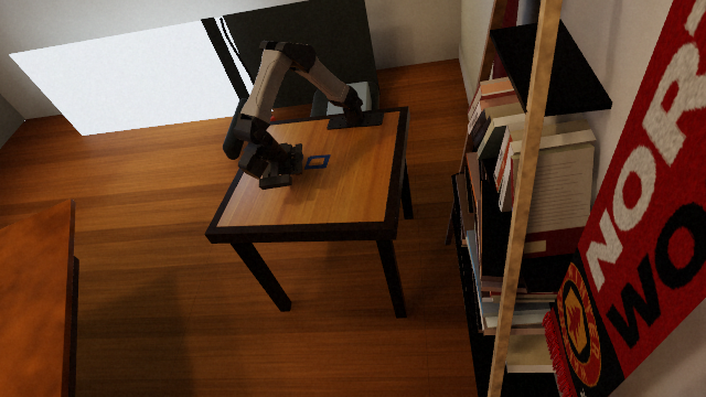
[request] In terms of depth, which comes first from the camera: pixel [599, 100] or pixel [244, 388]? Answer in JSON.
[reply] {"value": "pixel [599, 100]"}
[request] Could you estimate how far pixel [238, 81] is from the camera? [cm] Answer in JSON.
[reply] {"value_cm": 239}
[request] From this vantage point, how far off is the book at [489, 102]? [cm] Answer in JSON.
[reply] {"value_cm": 84}
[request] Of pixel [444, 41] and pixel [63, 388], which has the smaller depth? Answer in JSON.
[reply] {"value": "pixel [63, 388]"}
